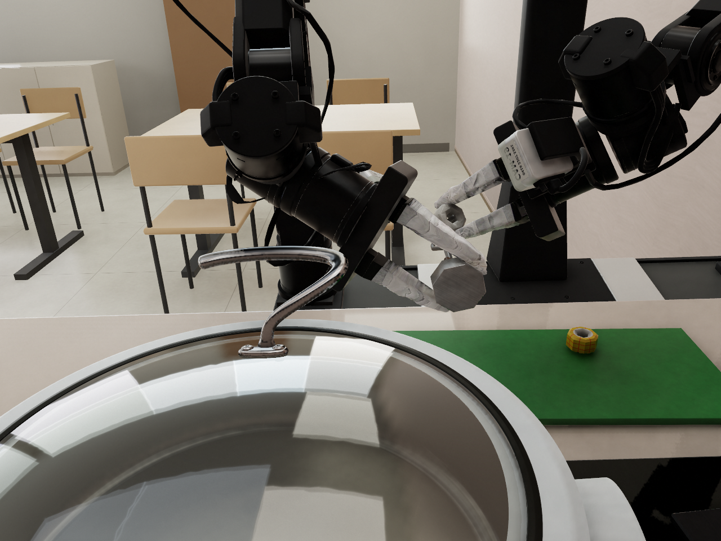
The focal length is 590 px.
How far does the camera sit from the yellow octagonal ring near <588, 340>?
A. 0.583m
B. 0.906m
A
Estimate depth: point <547, 216>.
A. 0.496m
B. 0.230m
A
Estimate the camera's range to point <715, 190>.
A. 1.329m
B. 0.847m
A
Please identify which of point <634, 371> and point <293, 171> is nearest the camera.
A. point <293, 171>
B. point <634, 371>
A
From where this photo was taken, how far away is point <240, 65>?
A. 0.465m
B. 0.225m
A
What's the depth to point <377, 144>?
A. 2.235m
B. 0.757m
C. 1.300m
D. 0.440m
A
